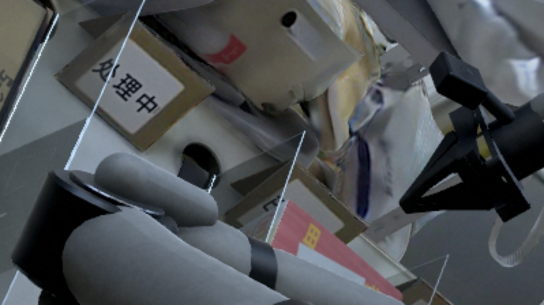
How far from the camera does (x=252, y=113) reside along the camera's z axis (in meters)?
2.135

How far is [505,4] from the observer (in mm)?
1946

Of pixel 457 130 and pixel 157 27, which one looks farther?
pixel 157 27

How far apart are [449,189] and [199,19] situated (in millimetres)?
321

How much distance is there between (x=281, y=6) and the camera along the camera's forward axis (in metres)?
2.093

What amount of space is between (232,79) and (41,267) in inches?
33.68

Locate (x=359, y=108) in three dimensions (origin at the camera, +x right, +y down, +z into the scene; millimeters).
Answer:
(98, -50, 2405)

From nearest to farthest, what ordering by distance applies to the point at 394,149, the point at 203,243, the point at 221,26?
the point at 203,243, the point at 221,26, the point at 394,149

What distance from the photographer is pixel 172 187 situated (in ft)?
4.337

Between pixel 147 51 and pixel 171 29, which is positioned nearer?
pixel 147 51

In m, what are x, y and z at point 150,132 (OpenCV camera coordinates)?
(-0.111, -0.018, 1.951)

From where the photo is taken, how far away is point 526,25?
6.367 ft

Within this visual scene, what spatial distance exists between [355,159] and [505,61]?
0.424m

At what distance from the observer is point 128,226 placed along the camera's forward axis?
1.246 meters

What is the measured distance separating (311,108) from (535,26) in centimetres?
32.6

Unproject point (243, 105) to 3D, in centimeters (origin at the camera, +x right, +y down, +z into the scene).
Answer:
(-2.8, -4.7, 212.2)

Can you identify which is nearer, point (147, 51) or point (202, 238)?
point (202, 238)

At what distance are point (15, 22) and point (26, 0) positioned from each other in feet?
0.087

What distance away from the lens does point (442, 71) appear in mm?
1795

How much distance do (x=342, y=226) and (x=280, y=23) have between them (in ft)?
0.771

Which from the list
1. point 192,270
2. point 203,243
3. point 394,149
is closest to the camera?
point 192,270

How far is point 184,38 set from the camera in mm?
2054

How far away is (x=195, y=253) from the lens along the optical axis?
1210 millimetres
